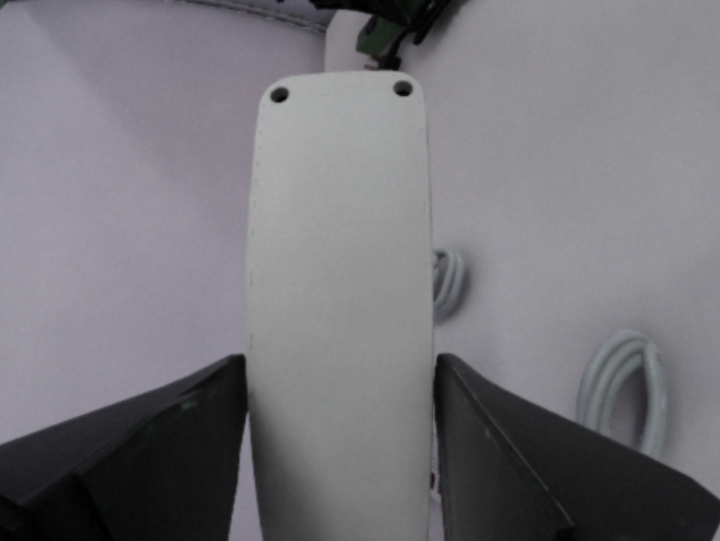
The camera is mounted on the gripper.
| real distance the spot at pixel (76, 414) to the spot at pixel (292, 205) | 465 mm |
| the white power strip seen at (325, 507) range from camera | 85 mm |
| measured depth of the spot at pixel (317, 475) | 86 mm |
